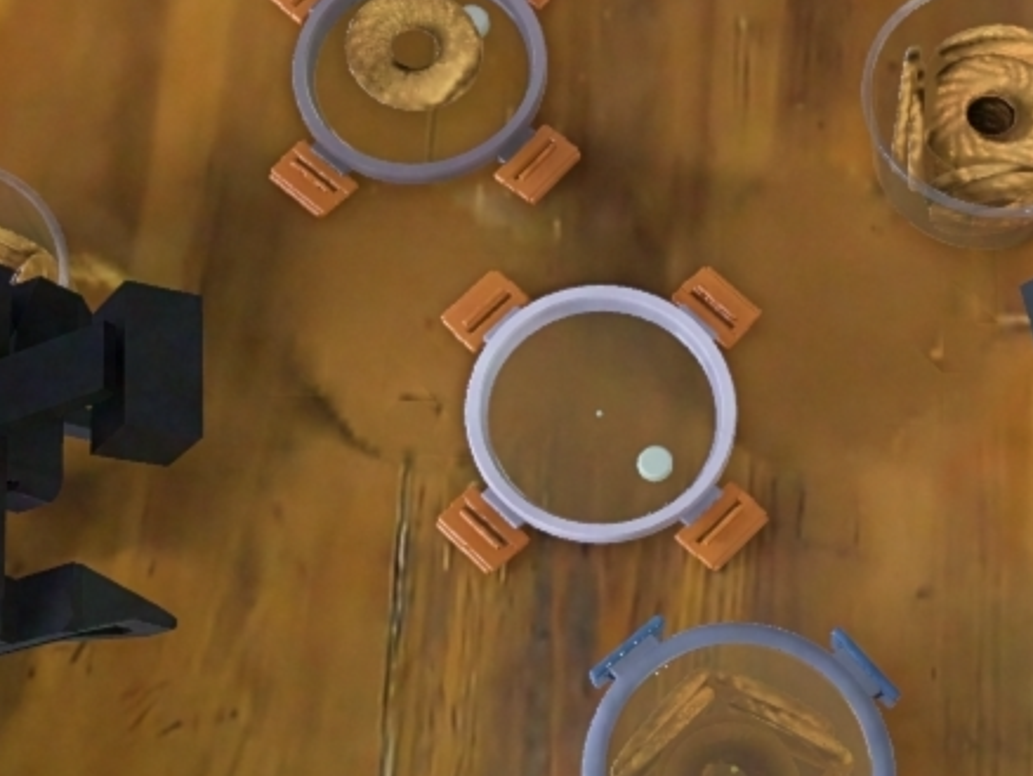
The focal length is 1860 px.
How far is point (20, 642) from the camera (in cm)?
54.4
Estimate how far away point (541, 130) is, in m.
0.86
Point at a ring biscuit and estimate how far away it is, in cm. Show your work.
Pixel: (371, 53)
Endpoints: (347, 49), (483, 49)
Span in pixels = 483 - 347 = 136 px
Real span: about 6.3 cm
Depth = focal length * real span / span in pixels = 1860 * 6.3 / 136 = 86.2 cm
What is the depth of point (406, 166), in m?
0.85
